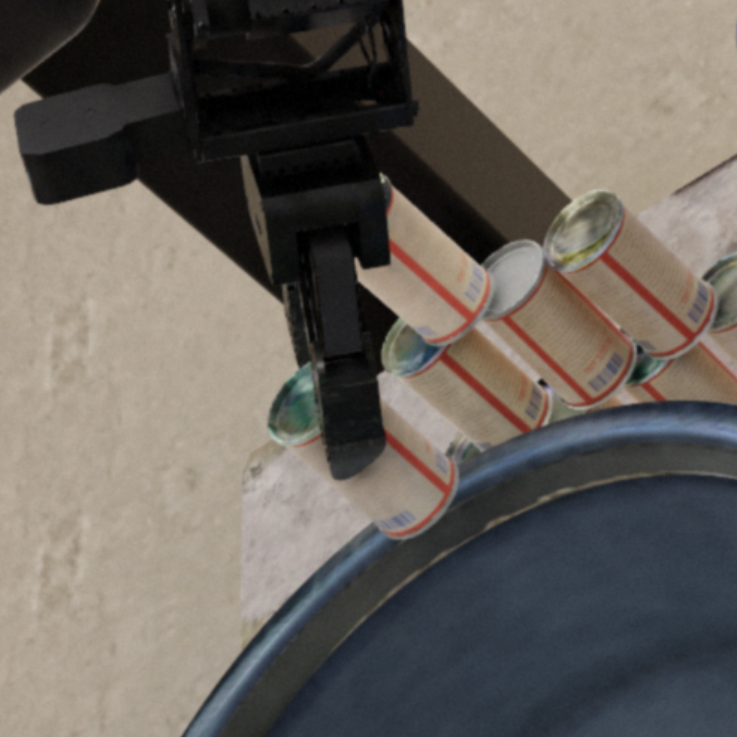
Measured from the camera, the spot at pixel column 619, row 447 is 4.2 feet away.
In this photo, of the spot at pixel column 480, row 205 and the spot at pixel column 39, row 53, the more distant one is the spot at pixel column 480, row 205.
Seen from the camera, the spot at pixel column 431, row 546 lies at a depth of 4.4 feet.
The photo places the spot at pixel column 603, row 368 at a depth of 4.5 feet.
From where the picture was taken, the spot at pixel column 238, row 709 is about 4.4 feet away.
The spot at pixel column 27, row 53 sits 4.7 feet from the camera.
